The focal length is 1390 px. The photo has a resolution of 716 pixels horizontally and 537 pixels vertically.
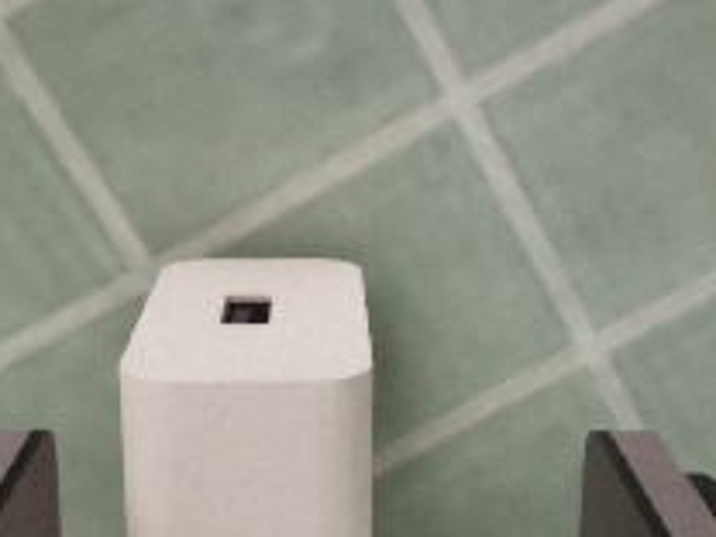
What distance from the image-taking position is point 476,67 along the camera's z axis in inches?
7.11

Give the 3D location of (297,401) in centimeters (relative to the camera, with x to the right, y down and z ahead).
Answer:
(-0.6, 1.3, 13.6)

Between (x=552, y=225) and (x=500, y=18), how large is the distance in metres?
0.028

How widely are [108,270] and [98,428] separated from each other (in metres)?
0.023

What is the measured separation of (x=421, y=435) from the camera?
193 mm

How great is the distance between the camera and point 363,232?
0.185 metres

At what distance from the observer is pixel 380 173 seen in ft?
0.602

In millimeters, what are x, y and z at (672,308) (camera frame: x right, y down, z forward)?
(43, 5, 189)

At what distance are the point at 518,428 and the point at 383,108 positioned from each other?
1.90 inches

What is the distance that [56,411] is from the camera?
0.190 metres

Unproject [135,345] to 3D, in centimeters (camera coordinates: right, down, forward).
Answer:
(-2.3, 0.8, 14.6)

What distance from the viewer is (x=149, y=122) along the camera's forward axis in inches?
7.13

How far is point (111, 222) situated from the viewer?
18.4 centimetres

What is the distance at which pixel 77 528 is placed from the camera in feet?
0.638

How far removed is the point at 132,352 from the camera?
5.67 inches
